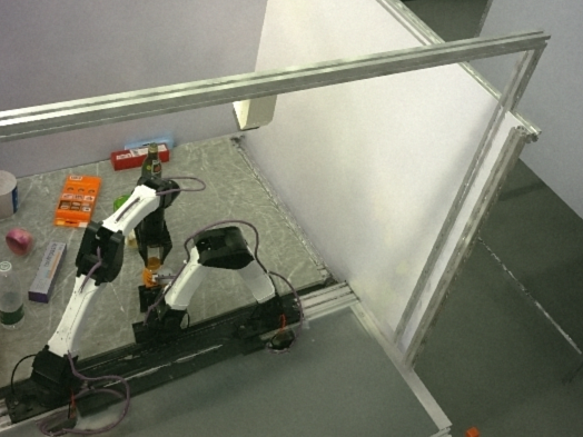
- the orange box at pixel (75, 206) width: 11 centimeters
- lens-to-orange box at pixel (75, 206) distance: 229 centimeters
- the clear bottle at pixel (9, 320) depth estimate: 193 centimeters
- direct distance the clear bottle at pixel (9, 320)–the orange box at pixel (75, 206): 46 centimeters
